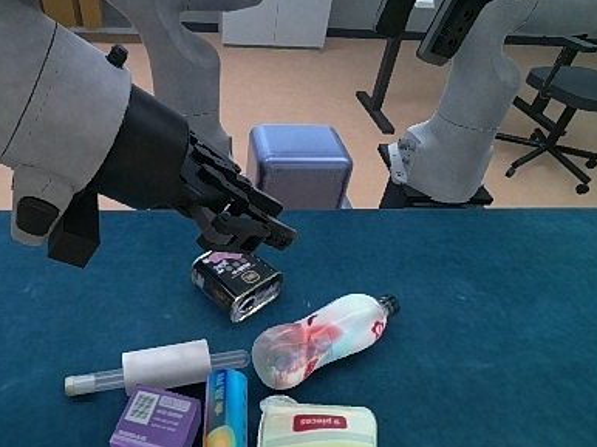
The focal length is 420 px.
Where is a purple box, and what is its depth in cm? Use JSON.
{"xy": [166, 441], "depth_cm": 40.3}
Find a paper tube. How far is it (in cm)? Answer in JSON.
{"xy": [186, 370], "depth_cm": 46.9}
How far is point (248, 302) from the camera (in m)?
0.56
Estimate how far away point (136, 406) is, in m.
0.43
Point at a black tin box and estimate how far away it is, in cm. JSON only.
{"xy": [249, 288], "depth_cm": 55.0}
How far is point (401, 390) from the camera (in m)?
0.51
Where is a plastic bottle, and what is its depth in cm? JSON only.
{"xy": [322, 345], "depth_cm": 48.6}
